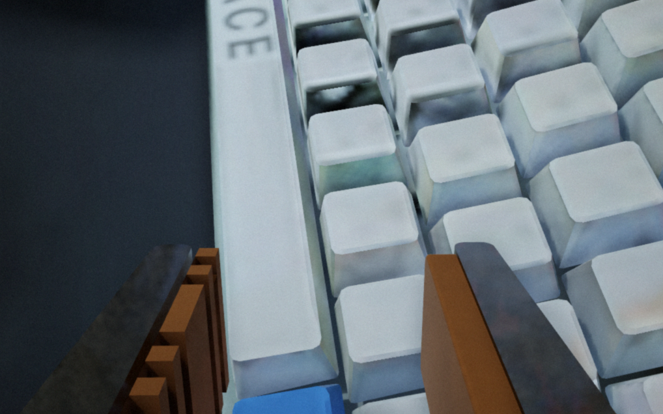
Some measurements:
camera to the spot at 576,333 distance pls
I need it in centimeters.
8.9 centimetres or so.

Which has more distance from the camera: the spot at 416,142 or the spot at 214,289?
The spot at 416,142 is the farther one.

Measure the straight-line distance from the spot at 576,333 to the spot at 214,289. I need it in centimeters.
Just about 5.2 centimetres.

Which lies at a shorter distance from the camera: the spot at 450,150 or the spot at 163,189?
That would be the spot at 450,150.

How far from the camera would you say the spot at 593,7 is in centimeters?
It's roughly 12.2 centimetres from the lens.

